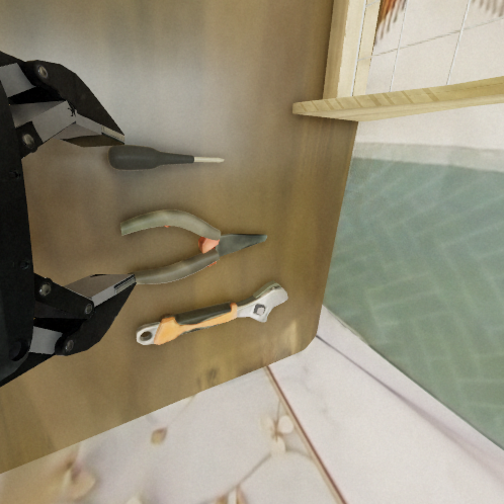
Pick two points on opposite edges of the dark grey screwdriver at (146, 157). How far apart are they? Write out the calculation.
Real size ≈ 8.8 cm
Opposite edges: (107, 157), (206, 157)
Size in pixels = 206 - 107 = 99 px
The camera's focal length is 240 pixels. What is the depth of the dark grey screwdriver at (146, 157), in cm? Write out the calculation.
Depth = focal length * real size / size in pixels = 240 * 8.8 / 99 = 21.3 cm
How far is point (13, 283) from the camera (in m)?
0.064
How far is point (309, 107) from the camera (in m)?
0.265
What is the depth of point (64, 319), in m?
0.111
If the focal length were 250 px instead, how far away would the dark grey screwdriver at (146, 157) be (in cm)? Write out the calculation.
Depth = focal length * real size / size in pixels = 250 * 8.8 / 99 = 22.2 cm
